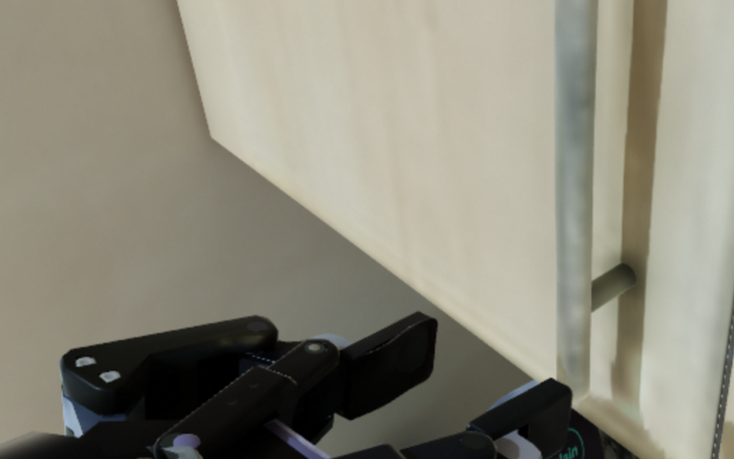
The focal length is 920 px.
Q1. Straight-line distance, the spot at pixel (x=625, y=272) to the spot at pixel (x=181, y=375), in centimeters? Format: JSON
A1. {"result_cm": 15.7}

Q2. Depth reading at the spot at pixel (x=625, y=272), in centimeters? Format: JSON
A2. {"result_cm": 31.7}

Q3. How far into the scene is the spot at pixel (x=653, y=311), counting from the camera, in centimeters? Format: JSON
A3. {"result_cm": 31.9}

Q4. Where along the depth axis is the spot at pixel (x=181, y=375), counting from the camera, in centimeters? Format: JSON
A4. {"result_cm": 25.3}

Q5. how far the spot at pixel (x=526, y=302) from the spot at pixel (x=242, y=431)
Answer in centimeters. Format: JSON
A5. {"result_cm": 19.4}

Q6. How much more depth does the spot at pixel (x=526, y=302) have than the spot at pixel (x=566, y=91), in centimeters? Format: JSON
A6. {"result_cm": 12.8}

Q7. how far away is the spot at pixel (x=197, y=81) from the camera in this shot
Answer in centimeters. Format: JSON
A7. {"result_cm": 60.1}

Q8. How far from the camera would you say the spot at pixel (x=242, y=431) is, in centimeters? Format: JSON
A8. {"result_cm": 21.9}

